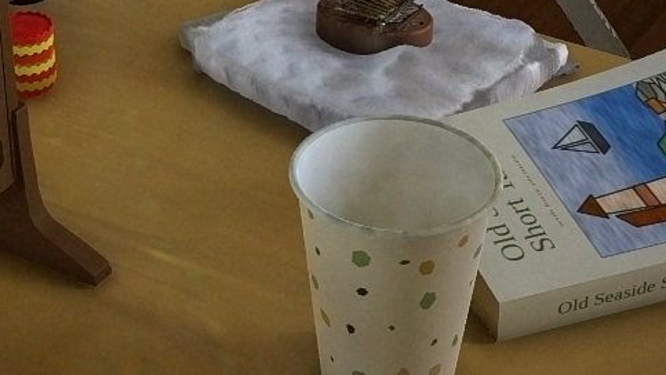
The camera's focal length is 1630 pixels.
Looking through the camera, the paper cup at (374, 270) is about 26 in away.
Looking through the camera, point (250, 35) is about 37 in away.
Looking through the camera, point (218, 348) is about 30 in away.
